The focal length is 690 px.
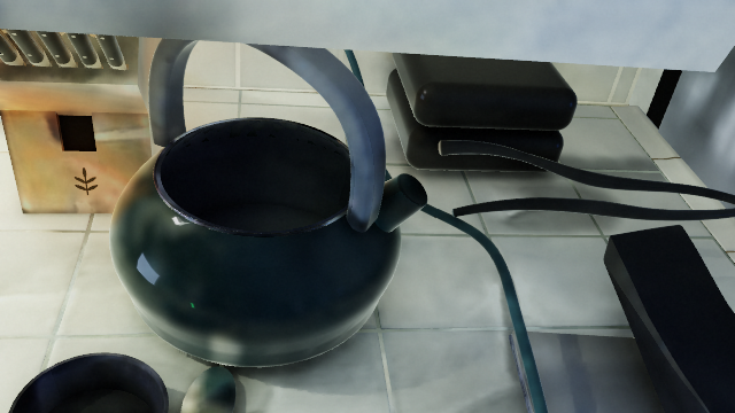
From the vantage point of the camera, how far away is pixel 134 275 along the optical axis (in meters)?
0.43

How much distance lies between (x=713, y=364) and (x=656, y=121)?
464 mm

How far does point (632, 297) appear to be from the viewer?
0.49 m

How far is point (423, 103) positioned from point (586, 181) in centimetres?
16.1

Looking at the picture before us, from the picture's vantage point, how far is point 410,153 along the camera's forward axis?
26.11 inches

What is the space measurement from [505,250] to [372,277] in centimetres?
18.4

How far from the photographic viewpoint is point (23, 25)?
0.32 metres

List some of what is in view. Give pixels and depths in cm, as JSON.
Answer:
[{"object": "dark kettle", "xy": [201, 221], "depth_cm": 42.0}]

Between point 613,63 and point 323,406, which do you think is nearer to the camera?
point 613,63

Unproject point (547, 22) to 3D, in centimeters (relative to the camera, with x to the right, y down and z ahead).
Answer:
(9.6, -9.9, 37.1)

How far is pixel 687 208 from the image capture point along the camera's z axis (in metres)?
0.68

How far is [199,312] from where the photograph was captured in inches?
16.34

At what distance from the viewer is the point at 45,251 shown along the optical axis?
528 mm

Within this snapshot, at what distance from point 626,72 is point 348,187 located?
43.4 cm

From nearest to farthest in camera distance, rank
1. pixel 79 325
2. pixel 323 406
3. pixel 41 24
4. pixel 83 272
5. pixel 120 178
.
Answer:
pixel 41 24
pixel 323 406
pixel 79 325
pixel 83 272
pixel 120 178

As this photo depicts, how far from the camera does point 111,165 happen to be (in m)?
0.55

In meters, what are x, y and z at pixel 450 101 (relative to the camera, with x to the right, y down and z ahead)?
(0.075, -0.095, 0.627)

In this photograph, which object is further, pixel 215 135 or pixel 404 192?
pixel 215 135
